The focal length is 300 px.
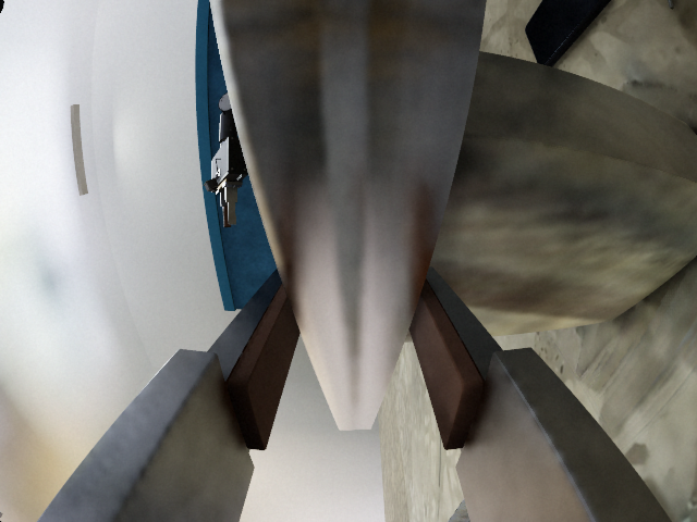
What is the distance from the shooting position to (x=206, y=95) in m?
0.89

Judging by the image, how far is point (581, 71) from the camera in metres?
0.19

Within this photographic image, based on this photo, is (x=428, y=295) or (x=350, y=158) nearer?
(x=350, y=158)

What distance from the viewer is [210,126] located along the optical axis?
0.94 meters

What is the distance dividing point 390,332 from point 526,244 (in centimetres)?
6.1

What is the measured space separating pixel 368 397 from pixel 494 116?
0.13 meters

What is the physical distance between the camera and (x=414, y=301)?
0.07 metres

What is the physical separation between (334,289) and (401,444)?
1470 millimetres

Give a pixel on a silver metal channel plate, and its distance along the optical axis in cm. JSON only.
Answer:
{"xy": [313, 139], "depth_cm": 3.5}

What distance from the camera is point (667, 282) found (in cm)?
12.7

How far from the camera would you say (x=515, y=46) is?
28.9 centimetres

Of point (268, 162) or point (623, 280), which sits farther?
point (623, 280)

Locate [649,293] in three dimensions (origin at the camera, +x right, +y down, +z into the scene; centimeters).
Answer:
(21.7, 2.3, 14.1)

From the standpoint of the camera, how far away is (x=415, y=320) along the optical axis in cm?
7.0

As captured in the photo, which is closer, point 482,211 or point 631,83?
point 482,211

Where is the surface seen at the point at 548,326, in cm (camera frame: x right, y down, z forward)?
(14.2, 4.7, 18.0)

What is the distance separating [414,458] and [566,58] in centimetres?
118.1

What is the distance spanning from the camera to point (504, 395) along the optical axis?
3.0 cm
